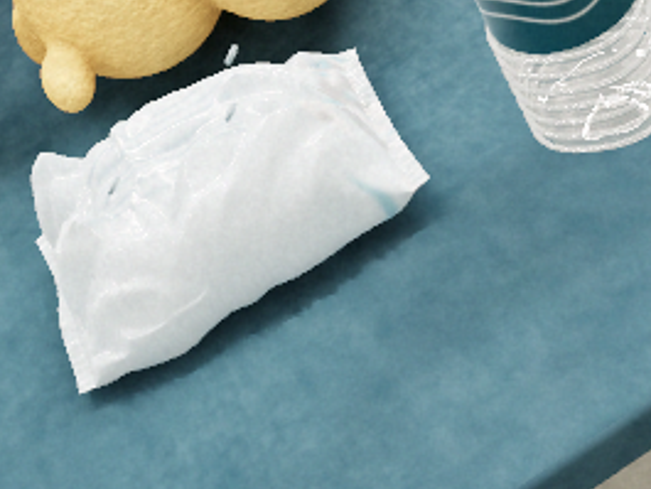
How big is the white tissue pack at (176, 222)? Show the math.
Actual span ≈ 16.7 cm
Endpoints: (56, 279), (390, 123)
Span in the image = sqrt((390 - 56)^2 + (279 - 123)^2) = 369 px
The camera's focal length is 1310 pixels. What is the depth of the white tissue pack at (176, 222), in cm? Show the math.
Depth = focal length * actual span / span in the image = 1310 * 16.7 / 369 = 59.3 cm
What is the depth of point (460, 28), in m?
0.627
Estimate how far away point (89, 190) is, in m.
0.602
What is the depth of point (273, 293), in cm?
58.9
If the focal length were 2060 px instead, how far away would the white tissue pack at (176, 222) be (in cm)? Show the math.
Depth = focal length * actual span / span in the image = 2060 * 16.7 / 369 = 93.2 cm
